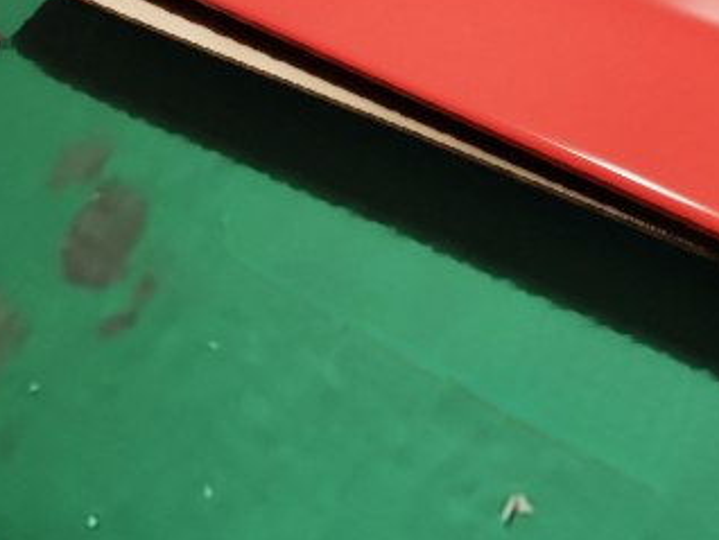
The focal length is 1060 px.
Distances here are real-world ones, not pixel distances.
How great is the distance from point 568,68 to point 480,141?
0.99 inches

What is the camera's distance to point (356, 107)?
9.78 inches

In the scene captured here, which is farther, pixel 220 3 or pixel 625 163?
pixel 220 3

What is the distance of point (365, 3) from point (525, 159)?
0.057 m

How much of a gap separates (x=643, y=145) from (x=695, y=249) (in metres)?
0.025

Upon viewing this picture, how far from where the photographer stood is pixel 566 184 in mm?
226

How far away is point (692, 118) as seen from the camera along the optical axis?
0.727 feet

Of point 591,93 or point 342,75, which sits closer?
point 591,93

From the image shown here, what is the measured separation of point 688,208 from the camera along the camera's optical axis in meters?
0.209

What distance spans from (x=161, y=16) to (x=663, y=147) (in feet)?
0.440

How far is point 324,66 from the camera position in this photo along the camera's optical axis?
0.260 m

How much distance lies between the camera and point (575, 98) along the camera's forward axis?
230 mm

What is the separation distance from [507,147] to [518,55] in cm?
2.2

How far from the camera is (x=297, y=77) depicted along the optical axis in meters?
0.257

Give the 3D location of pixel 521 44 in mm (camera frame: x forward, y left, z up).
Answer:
(242, -37, 51)

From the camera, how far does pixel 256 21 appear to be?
261 millimetres

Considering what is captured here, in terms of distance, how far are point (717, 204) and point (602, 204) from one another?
24 mm

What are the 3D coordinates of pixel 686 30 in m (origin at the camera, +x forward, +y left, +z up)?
(0.241, -0.075, 0.055)

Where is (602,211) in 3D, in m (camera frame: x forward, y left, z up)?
(0.222, -0.051, 0.013)

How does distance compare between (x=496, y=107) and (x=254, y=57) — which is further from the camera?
(x=254, y=57)

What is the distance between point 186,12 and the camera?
279mm
